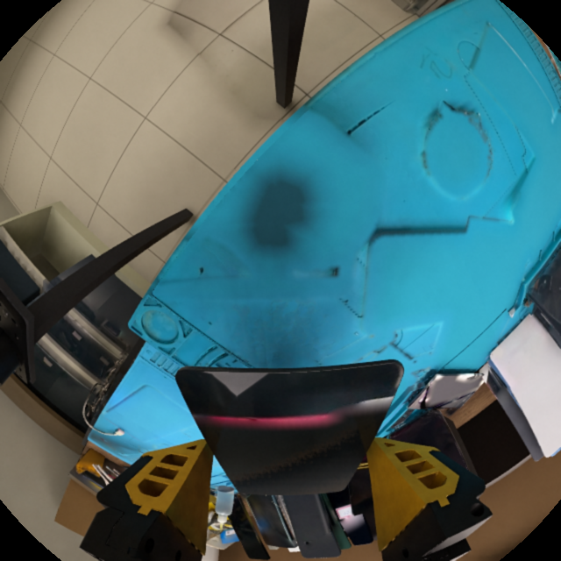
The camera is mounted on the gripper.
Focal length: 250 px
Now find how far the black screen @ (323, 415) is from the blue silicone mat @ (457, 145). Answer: 0.173 m
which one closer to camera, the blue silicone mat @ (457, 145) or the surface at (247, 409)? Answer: the surface at (247, 409)
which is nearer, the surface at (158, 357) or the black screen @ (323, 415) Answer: the black screen @ (323, 415)
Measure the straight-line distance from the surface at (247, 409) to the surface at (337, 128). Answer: 0.143 m
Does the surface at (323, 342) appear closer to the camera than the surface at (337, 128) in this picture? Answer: no
